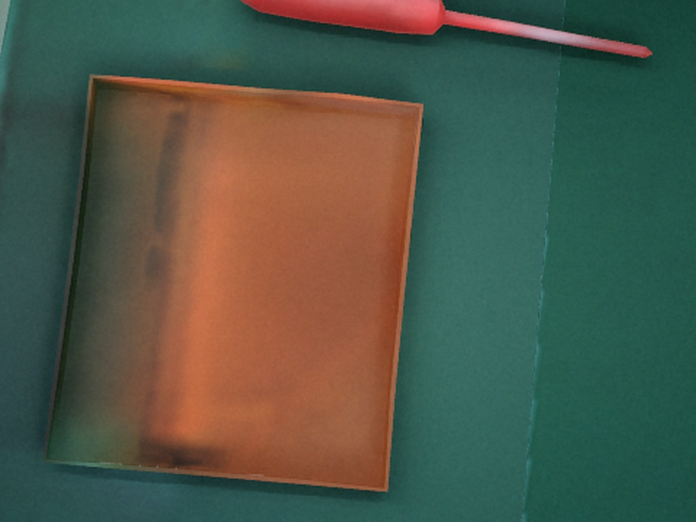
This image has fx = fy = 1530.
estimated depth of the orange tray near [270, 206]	27.4 inches.
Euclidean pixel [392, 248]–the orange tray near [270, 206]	2.3 inches.
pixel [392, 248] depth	27.4 inches.
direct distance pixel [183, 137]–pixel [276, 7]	2.8 inches.
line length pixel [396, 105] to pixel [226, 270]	4.2 inches.
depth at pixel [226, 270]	27.3 inches.
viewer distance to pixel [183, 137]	27.5 inches.
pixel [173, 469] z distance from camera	26.1 inches.
